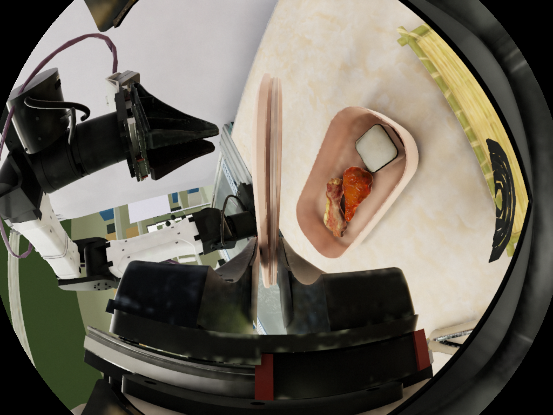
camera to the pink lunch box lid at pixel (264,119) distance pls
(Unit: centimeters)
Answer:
approx. 7.3 cm
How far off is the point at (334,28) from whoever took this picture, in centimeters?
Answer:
approx. 18.8 cm
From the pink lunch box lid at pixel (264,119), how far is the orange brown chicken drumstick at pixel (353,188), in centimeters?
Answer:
approx. 17.5 cm
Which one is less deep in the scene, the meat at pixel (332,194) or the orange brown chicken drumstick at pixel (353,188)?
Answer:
the orange brown chicken drumstick
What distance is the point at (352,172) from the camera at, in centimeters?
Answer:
approx. 21.6 cm
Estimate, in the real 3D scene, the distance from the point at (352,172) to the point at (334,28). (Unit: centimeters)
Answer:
approx. 20.7 cm
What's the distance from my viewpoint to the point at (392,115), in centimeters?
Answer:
approx. 17.7 cm
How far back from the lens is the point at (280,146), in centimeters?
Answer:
approx. 7.8 cm
